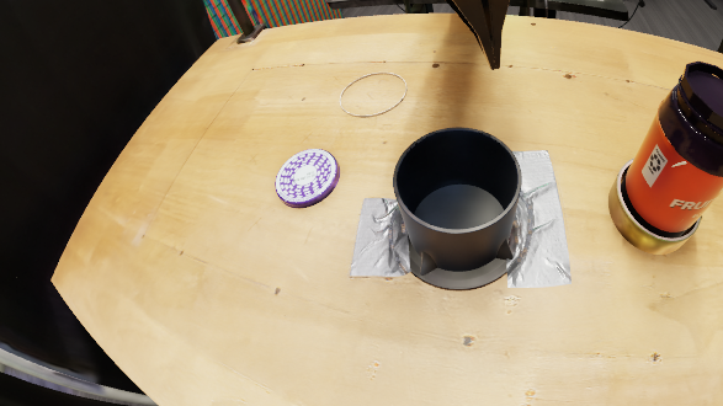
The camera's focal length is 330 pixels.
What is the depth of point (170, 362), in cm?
21.5
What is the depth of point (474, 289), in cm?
22.2
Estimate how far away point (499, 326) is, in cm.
20.3
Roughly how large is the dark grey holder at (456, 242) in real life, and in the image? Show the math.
Real size ~ 11.4 cm
Edge pixels: (457, 126), (457, 291)
Apparent size = 291 - 126 = 165 px
